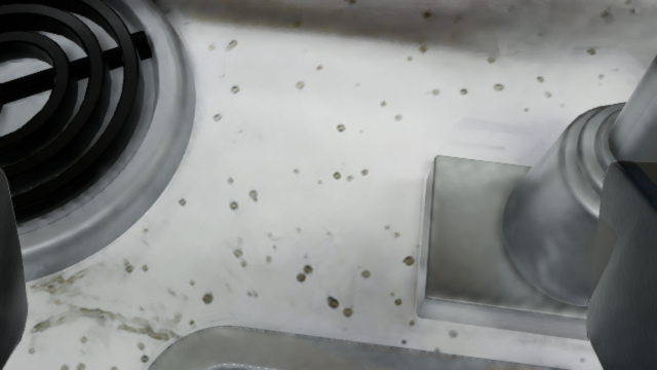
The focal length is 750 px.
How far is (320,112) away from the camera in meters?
0.27

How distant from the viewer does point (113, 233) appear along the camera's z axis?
9.77 inches

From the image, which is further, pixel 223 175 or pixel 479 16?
pixel 479 16

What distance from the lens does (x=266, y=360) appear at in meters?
0.23

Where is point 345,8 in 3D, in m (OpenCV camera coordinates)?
(0.007, -0.069, 0.295)

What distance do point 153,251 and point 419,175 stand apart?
94 mm

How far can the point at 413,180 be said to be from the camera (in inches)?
10.32

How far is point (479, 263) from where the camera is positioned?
0.756 feet

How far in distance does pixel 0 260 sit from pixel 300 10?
228mm

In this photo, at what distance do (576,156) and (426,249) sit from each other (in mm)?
63

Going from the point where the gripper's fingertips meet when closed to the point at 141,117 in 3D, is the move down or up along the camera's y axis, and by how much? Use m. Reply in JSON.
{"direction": "up", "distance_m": 0.029}

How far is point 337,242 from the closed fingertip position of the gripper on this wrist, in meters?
0.16

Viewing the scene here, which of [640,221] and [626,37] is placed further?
[626,37]

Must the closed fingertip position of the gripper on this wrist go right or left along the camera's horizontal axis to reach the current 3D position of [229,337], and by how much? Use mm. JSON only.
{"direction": "left", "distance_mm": 28}

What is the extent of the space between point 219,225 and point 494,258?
9.1 centimetres

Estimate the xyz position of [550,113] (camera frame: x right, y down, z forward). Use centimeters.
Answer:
(8.1, -2.6, 27.5)

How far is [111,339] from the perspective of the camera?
0.24 meters

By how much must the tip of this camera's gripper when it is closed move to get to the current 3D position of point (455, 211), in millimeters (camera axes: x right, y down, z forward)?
(43, 3, 146)

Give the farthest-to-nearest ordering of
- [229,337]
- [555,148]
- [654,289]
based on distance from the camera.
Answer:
[229,337], [555,148], [654,289]

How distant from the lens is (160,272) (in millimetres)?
246

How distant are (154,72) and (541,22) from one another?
0.491ft

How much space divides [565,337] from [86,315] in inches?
5.98

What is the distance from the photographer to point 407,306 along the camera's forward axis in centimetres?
24.2

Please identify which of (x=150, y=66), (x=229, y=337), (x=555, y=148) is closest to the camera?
(x=555, y=148)

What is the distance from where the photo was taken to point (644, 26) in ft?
0.96

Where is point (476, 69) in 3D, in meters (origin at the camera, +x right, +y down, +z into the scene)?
(0.056, -0.044, 0.283)

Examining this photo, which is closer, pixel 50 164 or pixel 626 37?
pixel 50 164
